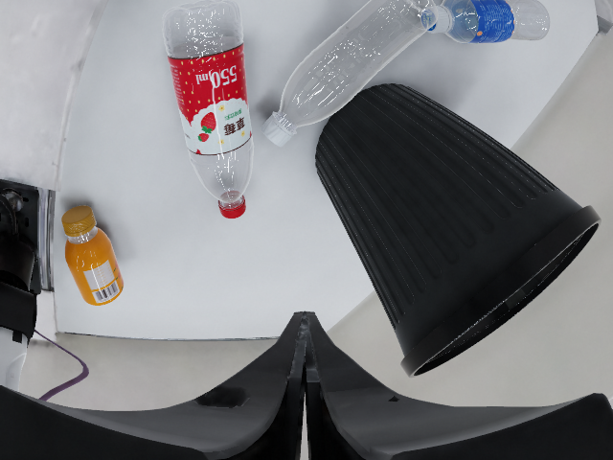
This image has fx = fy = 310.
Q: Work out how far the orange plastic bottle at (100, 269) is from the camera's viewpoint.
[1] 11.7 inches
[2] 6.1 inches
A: 1
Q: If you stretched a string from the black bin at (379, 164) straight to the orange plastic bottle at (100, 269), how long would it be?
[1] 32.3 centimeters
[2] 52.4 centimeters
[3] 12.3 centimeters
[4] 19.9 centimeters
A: 1
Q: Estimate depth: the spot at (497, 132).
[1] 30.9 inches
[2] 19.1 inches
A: 2
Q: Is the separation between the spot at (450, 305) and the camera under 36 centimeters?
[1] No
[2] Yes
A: 2
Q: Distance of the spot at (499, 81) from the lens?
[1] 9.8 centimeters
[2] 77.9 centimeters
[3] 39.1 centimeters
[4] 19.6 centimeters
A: 3
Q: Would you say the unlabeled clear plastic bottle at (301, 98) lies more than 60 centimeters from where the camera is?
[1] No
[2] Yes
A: 1
